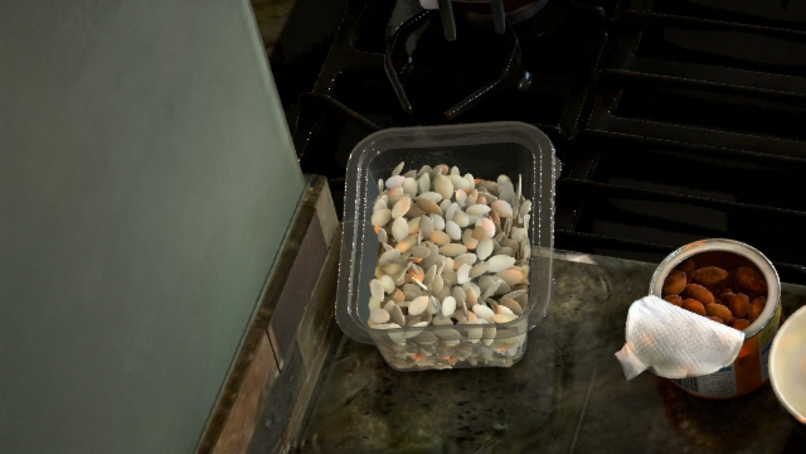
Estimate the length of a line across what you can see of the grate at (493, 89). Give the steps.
Physical span ~ 22.7 cm
Edges: (322, 67), (590, 102)
Span in pixels = sqrt((590 - 322)**2 + (102 - 67)**2) = 270 px
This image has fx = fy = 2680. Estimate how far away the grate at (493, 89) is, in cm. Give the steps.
Depth = focal length * physical span / span in pixels = 2680 * 22.7 / 270 = 225.3 cm
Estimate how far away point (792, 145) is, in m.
2.068
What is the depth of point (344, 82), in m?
2.223
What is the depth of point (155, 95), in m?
1.526
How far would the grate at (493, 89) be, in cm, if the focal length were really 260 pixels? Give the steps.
Depth = focal length * physical span / span in pixels = 260 * 22.7 / 270 = 21.9 cm
